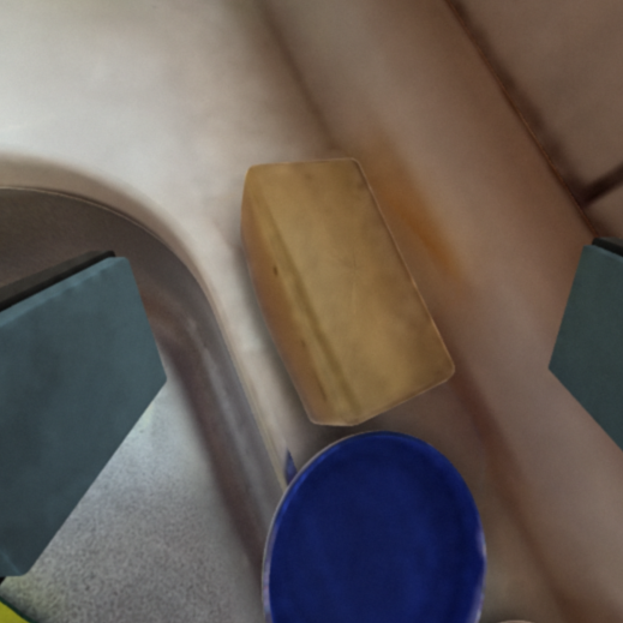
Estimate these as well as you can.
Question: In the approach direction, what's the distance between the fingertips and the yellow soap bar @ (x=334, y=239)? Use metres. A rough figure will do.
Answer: I'd say 0.05 metres.

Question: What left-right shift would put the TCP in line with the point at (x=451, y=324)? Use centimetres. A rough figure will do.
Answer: Close to 5 centimetres to the right.

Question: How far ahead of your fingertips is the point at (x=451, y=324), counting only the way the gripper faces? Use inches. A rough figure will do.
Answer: Roughly 3 inches ahead of the tips.

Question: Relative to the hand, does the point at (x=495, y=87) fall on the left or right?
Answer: My answer: right.

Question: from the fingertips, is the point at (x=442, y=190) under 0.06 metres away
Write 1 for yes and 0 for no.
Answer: 0

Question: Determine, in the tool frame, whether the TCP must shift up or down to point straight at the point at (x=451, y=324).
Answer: It's down.

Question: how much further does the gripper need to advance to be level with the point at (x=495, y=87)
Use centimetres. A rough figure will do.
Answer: Still 8 centimetres.

